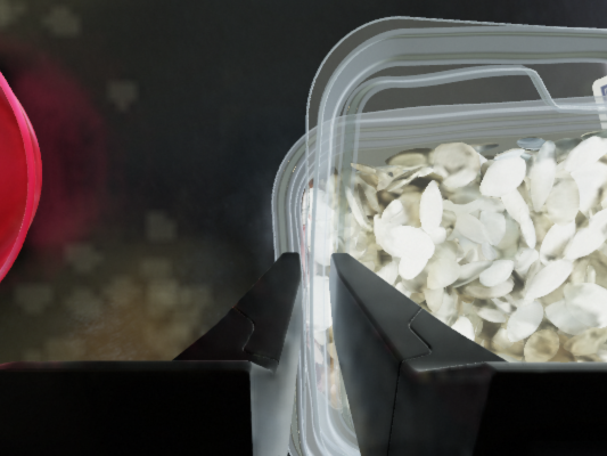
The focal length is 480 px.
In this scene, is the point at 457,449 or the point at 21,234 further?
the point at 21,234

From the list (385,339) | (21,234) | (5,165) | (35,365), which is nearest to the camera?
(35,365)

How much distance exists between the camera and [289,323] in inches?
3.20

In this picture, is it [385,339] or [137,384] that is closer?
[137,384]

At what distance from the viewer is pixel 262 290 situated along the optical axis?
9.2 cm

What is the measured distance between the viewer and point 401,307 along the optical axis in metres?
0.086

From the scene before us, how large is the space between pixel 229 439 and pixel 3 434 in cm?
2.2

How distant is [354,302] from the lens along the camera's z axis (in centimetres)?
9.1

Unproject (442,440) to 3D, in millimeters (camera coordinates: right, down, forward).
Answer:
(16, 25, 56)

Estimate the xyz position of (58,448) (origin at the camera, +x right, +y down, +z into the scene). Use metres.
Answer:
(-0.025, 0.022, 0.047)

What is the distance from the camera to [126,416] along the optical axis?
0.150 ft

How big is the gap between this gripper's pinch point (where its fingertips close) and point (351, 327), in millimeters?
28

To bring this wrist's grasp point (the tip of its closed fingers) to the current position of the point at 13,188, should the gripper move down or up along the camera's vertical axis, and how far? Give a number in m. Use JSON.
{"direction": "up", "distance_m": 0.027}

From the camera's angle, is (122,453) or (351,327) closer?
(122,453)

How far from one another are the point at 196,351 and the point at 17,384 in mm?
28

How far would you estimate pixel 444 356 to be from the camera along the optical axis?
0.229 ft

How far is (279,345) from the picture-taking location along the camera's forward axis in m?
0.072

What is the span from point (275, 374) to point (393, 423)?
0.071 feet

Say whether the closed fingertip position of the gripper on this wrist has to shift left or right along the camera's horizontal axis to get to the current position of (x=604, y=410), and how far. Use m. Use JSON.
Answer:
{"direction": "right", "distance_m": 0.027}

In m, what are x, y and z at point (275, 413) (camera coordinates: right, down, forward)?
(-0.004, 0.026, 0.067)

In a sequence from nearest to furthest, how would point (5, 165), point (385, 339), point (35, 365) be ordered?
point (35, 365) < point (385, 339) < point (5, 165)

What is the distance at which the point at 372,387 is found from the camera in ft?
0.270

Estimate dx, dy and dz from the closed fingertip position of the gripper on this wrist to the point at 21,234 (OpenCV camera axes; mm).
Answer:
(-95, -9, 33)

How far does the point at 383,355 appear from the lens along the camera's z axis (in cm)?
7.6
